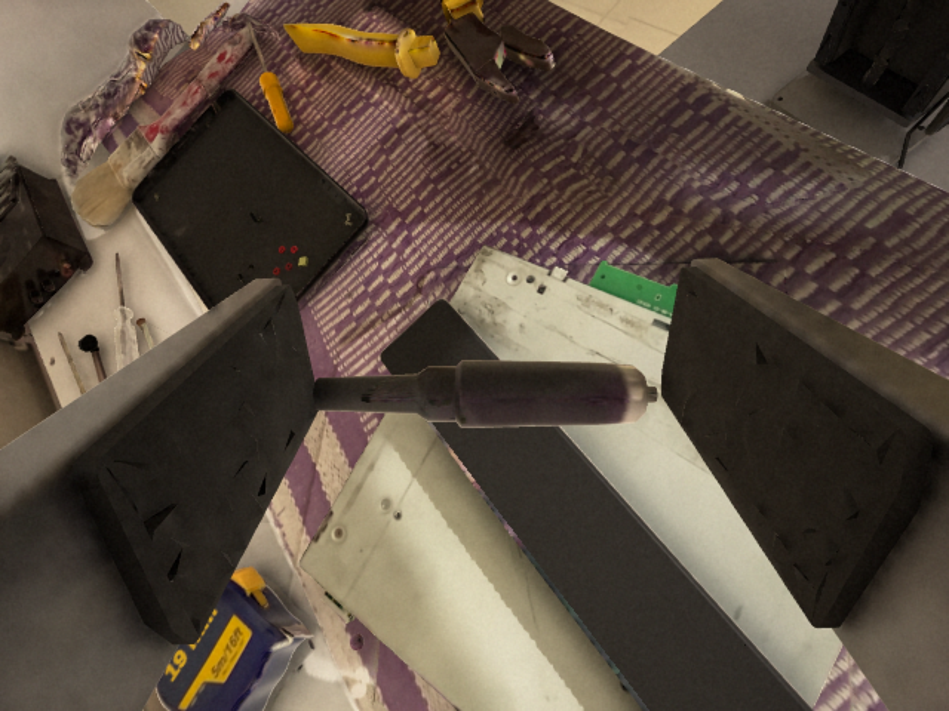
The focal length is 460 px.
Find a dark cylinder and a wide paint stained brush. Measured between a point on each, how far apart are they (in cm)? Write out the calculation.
Dark cylinder: pixel (592, 387), depth ~ 7.8 cm
Wide paint stained brush: pixel (149, 141), depth ~ 38.4 cm
Difference across the image ~ 34.2 cm
Depth difference = 38.4 - 7.8 = 30.6 cm
Distance = sqrt(difference across the image**2 + depth difference**2) = sqrt(34.2**2 + 30.6**2) = 45.9 cm
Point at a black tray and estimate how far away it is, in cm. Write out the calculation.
Position in the image: (233, 137)
Edges: (186, 278), (302, 151)
Apparent span = sqrt((302 - 186)**2 + (278 - 151)**2) = 172 px
Physical span ~ 12.3 cm
Distance = focal length * physical span / apparent span = 460 * 12.3 / 172 = 32.9 cm
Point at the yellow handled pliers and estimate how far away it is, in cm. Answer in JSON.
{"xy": [476, 46], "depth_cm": 28.2}
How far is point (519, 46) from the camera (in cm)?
27.0
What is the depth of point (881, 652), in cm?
4.0
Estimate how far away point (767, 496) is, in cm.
5.2
